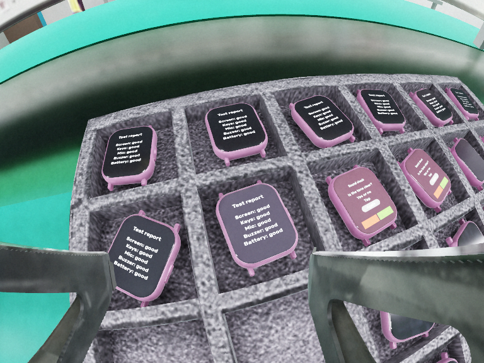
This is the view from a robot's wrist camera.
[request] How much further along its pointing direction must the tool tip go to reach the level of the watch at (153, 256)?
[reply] About 0.05 metres
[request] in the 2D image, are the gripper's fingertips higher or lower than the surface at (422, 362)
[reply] Higher
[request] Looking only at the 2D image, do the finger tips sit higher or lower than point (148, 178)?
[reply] Lower
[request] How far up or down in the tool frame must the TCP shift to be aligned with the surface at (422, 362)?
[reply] Down 0.07 metres
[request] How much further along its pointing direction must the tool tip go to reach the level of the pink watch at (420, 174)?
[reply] About 0.08 metres
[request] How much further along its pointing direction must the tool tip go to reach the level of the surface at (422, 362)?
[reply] About 0.01 metres
